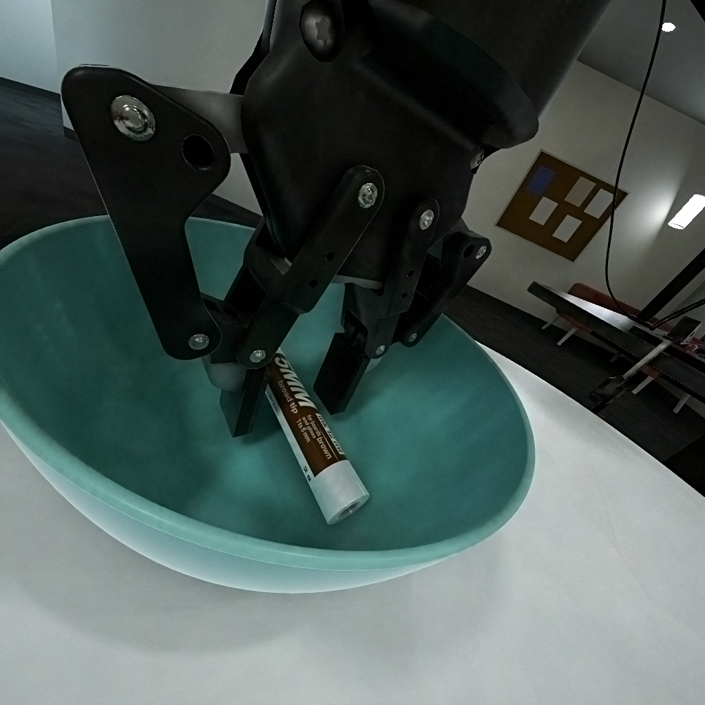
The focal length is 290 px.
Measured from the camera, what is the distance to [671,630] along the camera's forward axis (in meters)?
0.138

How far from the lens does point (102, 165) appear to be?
49mm

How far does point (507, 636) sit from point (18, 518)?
0.549 feet

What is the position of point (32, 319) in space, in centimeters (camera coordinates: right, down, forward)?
(-8.4, -0.9, 7.7)

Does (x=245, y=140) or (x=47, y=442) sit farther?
(x=245, y=140)

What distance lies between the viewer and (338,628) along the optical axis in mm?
92

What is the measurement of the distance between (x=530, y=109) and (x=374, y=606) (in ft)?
0.485

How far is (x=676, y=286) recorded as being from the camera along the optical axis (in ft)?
2.004

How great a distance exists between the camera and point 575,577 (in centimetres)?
14.1

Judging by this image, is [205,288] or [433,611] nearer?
[433,611]

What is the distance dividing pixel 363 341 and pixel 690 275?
847mm

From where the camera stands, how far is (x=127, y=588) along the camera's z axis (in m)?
0.081

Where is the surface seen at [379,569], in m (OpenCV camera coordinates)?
(0.004, 0.034, 0.045)

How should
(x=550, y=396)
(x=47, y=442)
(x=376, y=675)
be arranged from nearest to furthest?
(x=47, y=442) → (x=376, y=675) → (x=550, y=396)

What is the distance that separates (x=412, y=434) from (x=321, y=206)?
4.65 inches

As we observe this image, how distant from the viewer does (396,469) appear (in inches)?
5.43

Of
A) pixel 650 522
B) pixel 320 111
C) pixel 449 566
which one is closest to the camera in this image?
pixel 320 111

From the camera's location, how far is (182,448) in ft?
0.379

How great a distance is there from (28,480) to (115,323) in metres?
0.058

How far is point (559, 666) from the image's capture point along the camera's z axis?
0.107m

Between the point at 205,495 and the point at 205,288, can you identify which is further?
the point at 205,288

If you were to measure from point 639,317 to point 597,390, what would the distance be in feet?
1.540

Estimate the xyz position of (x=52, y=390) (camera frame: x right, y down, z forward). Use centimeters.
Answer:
(-8.1, 1.0, 7.8)
